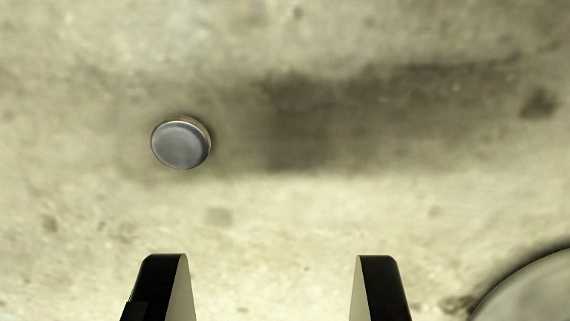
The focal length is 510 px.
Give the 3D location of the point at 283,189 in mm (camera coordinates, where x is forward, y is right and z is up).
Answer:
(143, 0, -8)

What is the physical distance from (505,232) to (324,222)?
0.055 metres

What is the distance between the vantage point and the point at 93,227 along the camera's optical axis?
5.86 inches

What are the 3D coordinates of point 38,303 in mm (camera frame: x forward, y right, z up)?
(165, -80, -46)

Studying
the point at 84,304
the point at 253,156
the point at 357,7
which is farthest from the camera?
the point at 84,304

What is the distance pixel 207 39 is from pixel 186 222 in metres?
0.056

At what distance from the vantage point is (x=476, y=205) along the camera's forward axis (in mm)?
147

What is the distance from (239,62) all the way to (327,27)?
2.3 centimetres

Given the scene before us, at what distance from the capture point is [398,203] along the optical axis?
14.6 cm

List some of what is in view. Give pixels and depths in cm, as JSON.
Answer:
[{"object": "grey disc", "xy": [185, 146], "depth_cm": 13.1}]

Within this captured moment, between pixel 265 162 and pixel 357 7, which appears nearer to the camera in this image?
pixel 357 7

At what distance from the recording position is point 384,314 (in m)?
0.072

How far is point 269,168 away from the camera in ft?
0.456

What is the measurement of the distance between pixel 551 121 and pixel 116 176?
0.117m

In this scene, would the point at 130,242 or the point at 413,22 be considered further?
the point at 130,242

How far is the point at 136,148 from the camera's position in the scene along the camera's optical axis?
0.135 meters

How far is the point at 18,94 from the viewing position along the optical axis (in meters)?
0.127

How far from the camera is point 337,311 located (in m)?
0.169
